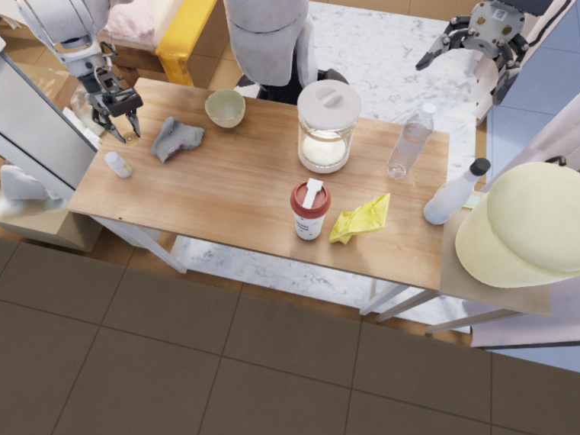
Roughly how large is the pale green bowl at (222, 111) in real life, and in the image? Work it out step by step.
Physical size: about 11.8 cm
Opposite edges: (212, 93), (240, 121)
Size in pixels = sqrt((240 - 212)^2 + (121 - 93)^2) = 40 px
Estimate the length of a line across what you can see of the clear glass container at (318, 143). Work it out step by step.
Physical size: about 13.6 cm
Opposite edges: (298, 142), (350, 146)
Size in pixels = sqrt((350 - 298)^2 + (146 - 142)^2) = 52 px
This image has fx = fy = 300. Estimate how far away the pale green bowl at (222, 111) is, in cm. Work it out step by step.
Depth = focal length * physical size / size in pixels = 300 * 11.8 / 40 = 88.5 cm
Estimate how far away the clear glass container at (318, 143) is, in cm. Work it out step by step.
Depth = focal length * physical size / size in pixels = 300 * 13.6 / 52 = 78.5 cm
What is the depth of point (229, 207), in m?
0.814
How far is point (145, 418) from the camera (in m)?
1.288
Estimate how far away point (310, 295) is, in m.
1.461
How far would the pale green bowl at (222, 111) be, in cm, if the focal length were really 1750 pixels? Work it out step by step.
Depth = focal length * physical size / size in pixels = 1750 * 11.8 / 40 = 516.2 cm
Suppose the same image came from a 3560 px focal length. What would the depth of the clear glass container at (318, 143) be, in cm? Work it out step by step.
Depth = focal length * physical size / size in pixels = 3560 * 13.6 / 52 = 931.1 cm
